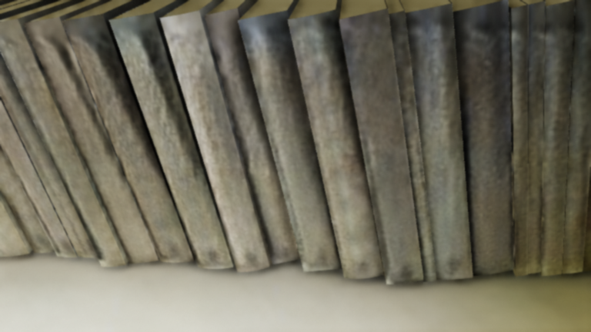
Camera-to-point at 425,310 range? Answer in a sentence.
Its depth is about 39.1 centimetres.

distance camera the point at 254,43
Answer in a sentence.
It's 33.5 centimetres away.

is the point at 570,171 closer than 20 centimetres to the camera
no

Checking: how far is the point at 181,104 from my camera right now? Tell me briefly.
Maybe 36.4 centimetres.

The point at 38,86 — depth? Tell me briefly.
Approximately 36.9 centimetres.

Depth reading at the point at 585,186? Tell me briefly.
About 36.7 centimetres from the camera.

